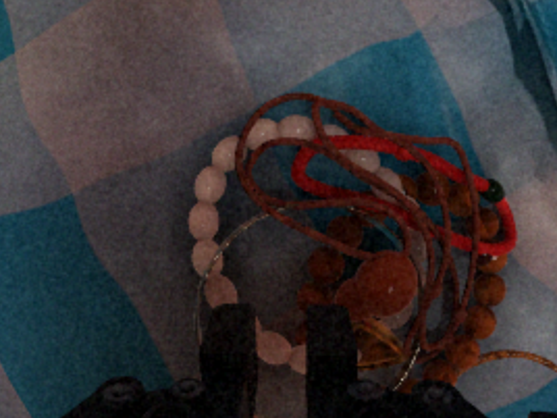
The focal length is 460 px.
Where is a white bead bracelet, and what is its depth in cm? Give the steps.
Location: (206, 196)
Edges: (195, 269), (221, 141)
Span in pixels = sqrt((221 - 195)**2 + (269 - 141)**2) = 131 px
Real span ~ 3.4 cm
Depth = focal length * real span / span in pixels = 460 * 3.4 / 131 = 11.9 cm
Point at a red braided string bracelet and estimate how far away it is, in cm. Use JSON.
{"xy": [497, 194], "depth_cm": 12.5}
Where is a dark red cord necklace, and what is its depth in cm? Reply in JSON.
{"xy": [389, 277], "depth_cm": 10.1}
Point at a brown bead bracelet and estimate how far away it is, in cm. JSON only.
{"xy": [487, 294], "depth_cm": 12.5}
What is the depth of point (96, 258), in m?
0.12
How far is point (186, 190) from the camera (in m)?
0.13
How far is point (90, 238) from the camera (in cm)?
12.1
